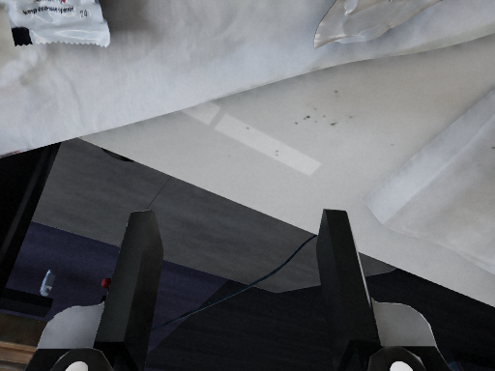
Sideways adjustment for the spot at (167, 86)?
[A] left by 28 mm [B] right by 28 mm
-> [A]
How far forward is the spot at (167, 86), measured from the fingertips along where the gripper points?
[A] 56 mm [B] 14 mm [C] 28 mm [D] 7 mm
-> [A]
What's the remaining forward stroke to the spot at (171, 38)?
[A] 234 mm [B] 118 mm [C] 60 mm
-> [C]
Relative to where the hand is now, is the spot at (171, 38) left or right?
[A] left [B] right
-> [A]
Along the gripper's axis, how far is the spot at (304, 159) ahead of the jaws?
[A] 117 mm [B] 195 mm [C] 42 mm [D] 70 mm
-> [D]
